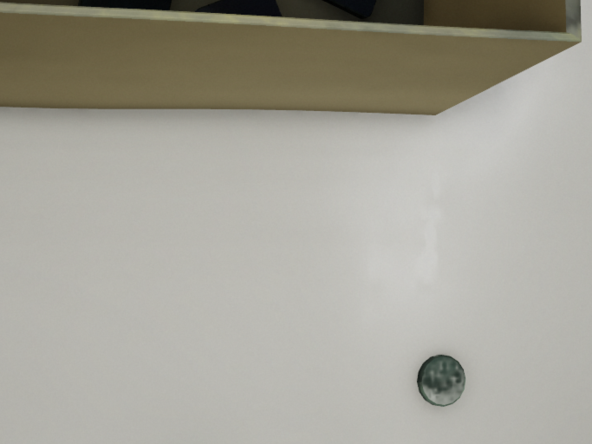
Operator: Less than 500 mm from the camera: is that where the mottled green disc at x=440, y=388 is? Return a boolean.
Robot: true
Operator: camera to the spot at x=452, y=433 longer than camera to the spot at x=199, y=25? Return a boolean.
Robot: true
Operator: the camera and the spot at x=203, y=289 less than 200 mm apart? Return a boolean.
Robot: false
